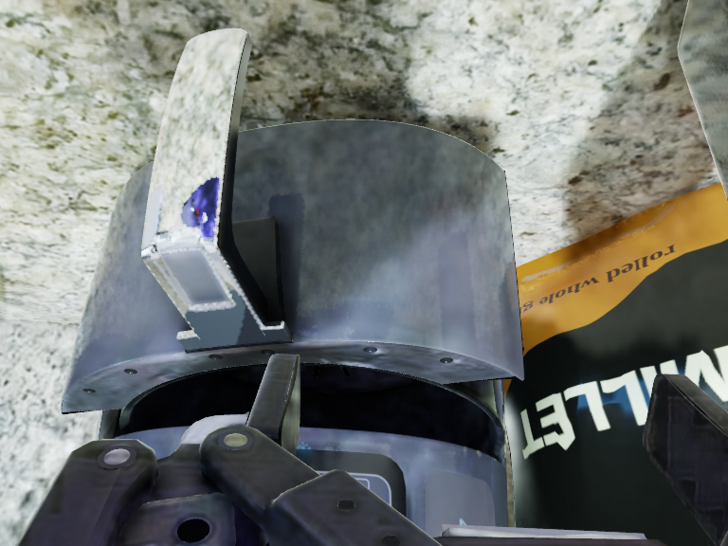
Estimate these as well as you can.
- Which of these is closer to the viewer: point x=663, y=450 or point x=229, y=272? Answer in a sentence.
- Between point x=663, y=450 and point x=229, y=272, the one closer to the camera is point x=663, y=450.
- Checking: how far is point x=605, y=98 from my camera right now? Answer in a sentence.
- From the viewpoint of this photo, point x=605, y=98 is 355 millimetres away.
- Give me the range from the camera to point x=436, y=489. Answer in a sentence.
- From the viewpoint of this photo, point x=436, y=489 is 328 millimetres away.
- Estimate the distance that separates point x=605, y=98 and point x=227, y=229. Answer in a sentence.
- Point x=227, y=229 lies at a distance from point x=605, y=98 of about 235 millimetres.
